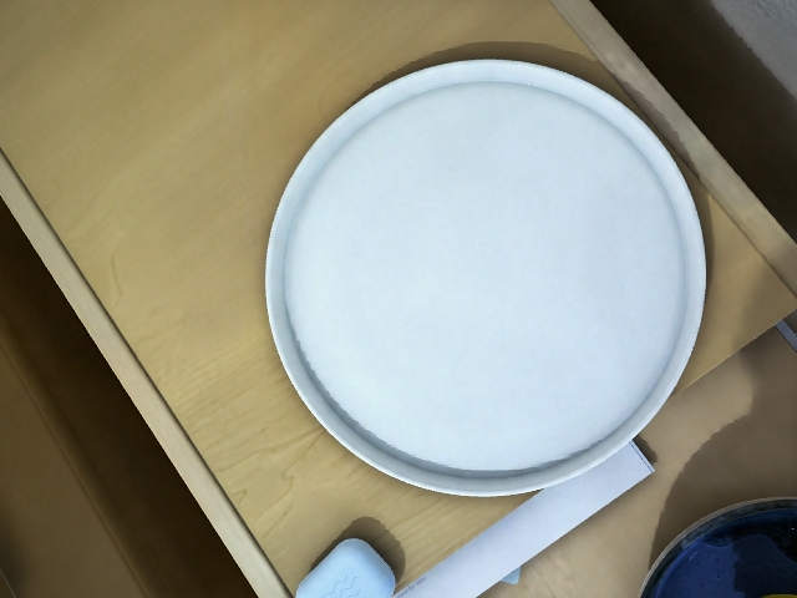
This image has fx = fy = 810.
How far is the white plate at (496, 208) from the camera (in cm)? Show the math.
True span ≈ 26.8 cm
Opposite edges: (265, 277), (706, 277)
Span in pixels = 706 - 265 = 441 px
Distance = focal length * true span / span in pixels = 810 * 26.8 / 441 = 49.2 cm
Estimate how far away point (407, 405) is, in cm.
49.9
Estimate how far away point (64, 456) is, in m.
0.59
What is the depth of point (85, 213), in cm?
56.1
